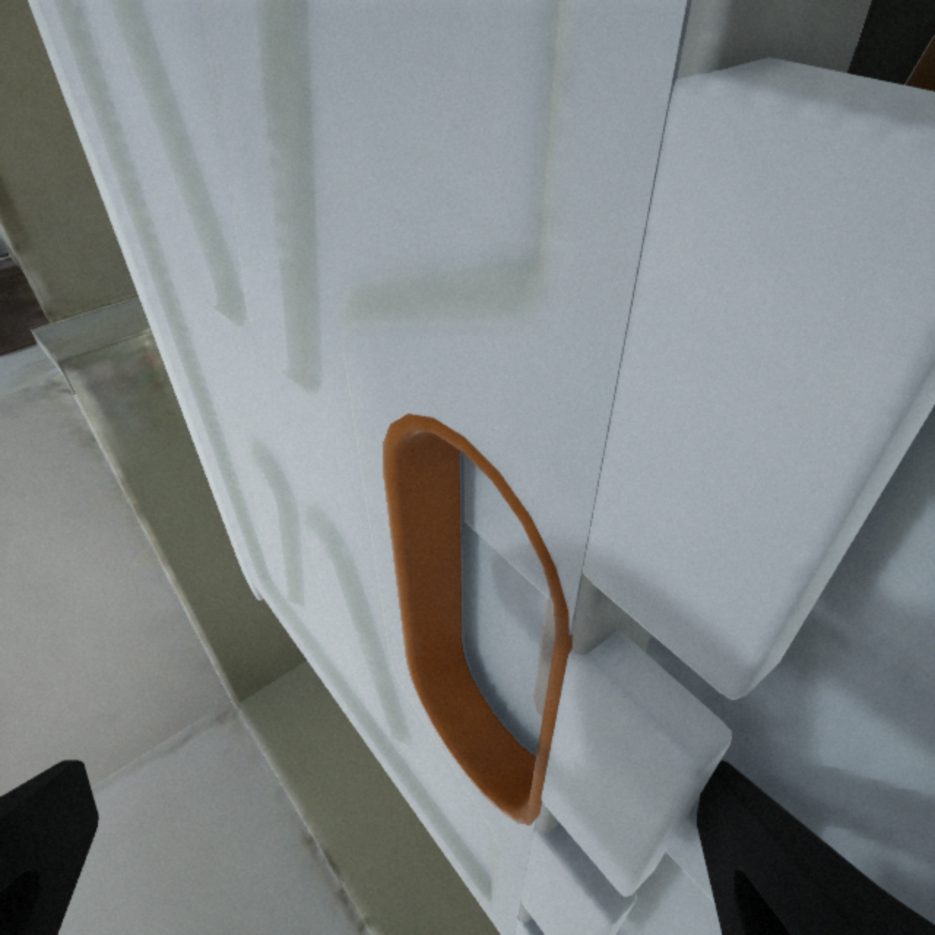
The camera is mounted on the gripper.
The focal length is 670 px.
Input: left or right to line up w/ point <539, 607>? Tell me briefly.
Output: Right, that's it.
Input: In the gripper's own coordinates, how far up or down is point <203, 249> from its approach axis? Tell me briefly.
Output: Approximately 78 millimetres up.
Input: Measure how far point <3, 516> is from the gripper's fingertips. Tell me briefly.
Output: Around 375 millimetres, I'd say.
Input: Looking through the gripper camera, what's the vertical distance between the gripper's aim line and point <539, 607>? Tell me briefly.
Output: Looks like 12 millimetres up.
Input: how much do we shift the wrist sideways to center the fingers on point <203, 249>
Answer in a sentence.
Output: I'd say 48 millimetres to the left.
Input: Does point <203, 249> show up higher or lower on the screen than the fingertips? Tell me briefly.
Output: Point <203, 249> is higher in the image.
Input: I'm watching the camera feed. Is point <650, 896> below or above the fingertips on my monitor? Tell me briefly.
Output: In the frame, point <650, 896> is below the fingertips.
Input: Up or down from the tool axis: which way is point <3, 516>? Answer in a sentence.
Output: The gripper should go down.
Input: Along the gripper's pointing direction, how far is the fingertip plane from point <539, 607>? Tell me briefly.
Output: Looks like 34 millimetres.
